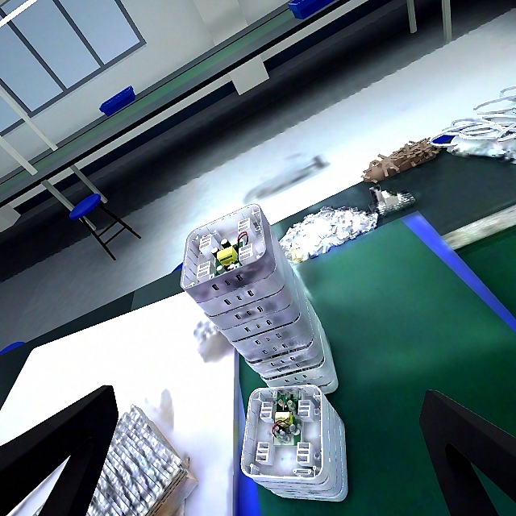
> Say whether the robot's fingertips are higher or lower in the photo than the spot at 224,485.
Higher
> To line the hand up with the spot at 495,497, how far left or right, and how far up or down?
Right 0.231 meters; down 0.260 meters
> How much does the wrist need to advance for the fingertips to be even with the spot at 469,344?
0.279 meters
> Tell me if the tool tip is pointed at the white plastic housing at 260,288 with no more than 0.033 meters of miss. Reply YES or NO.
NO
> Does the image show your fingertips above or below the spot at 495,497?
Above
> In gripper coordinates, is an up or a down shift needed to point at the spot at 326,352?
Down
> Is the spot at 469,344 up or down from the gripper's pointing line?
Down
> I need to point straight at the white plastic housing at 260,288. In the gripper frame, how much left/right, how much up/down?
Left 0.005 meters; down 0.060 meters
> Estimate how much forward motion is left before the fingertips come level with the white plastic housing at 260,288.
0.200 meters
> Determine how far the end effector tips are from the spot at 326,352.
0.354 meters
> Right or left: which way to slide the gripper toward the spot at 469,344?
Right
